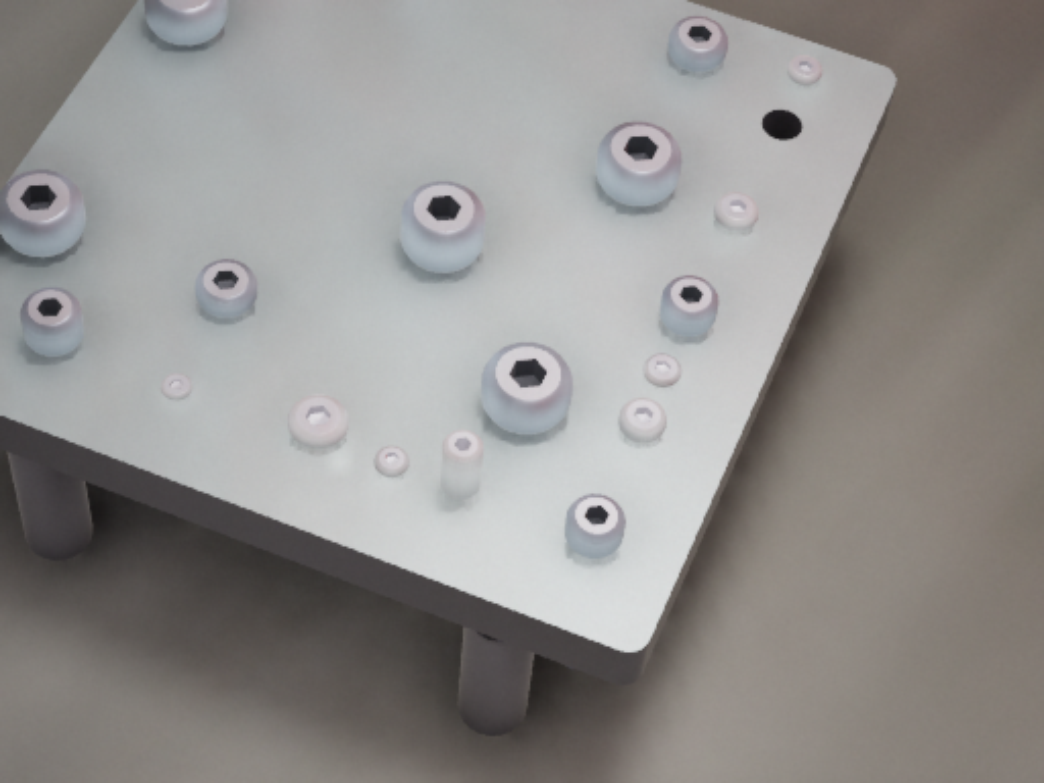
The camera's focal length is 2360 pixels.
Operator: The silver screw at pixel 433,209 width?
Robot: 12 millimeters
